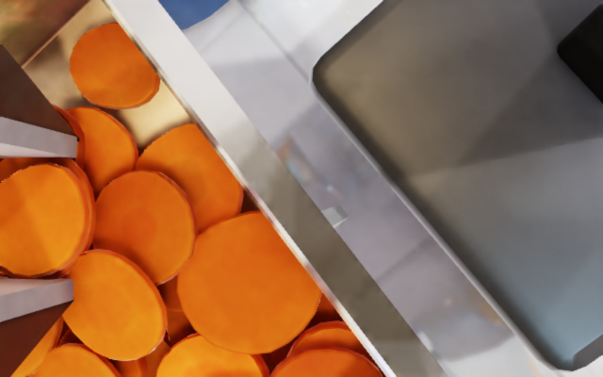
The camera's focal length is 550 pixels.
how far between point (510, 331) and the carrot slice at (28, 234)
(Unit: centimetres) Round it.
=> I get 94 centimetres.
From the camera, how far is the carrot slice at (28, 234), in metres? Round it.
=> Depth: 0.15 metres.
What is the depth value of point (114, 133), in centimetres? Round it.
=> 16 centimetres from the camera.
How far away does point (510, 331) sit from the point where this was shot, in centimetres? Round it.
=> I'd estimate 95 centimetres.
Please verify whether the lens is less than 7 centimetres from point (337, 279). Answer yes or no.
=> No.
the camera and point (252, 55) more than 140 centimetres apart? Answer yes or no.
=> No.
